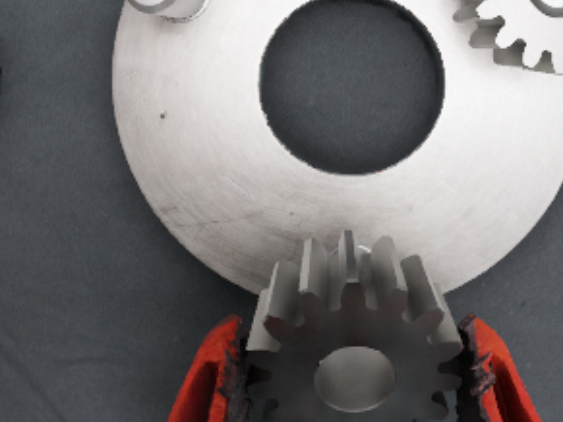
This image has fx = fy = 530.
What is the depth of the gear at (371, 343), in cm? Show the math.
True size ≈ 4.0 cm
Endpoints: (248, 343), (461, 343)
Apparent size = 461 − 248 = 213 px
Distance from the camera = focal length × true size ÷ apparent size = 530 × 4.0 ÷ 213 = 10.0 cm
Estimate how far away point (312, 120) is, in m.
0.151
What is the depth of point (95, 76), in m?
0.147
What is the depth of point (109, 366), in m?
0.179
